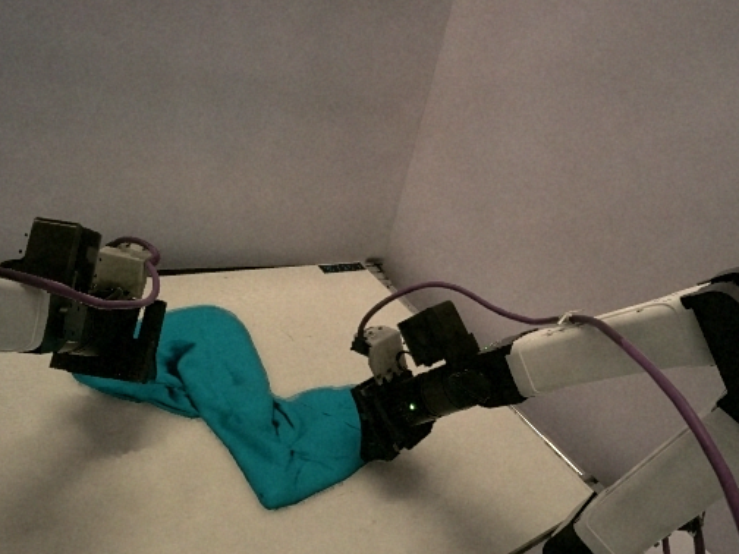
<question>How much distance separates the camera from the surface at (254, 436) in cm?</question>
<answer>68.4 cm or so.</answer>
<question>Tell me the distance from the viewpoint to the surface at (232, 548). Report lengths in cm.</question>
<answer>Estimated at 55.3 cm.</answer>
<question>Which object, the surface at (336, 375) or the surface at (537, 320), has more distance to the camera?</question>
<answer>I'd go with the surface at (336, 375).</answer>
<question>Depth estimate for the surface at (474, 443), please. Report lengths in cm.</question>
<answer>The surface at (474, 443) sits about 77.0 cm away.</answer>
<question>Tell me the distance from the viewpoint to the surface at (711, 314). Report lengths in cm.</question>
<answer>That's 34.1 cm.</answer>
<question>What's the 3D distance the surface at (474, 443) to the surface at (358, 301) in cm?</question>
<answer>About 39.6 cm apart.</answer>
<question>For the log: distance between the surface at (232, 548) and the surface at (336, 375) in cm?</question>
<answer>About 32.7 cm, straight-line.</answer>
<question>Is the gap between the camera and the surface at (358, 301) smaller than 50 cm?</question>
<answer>No</answer>
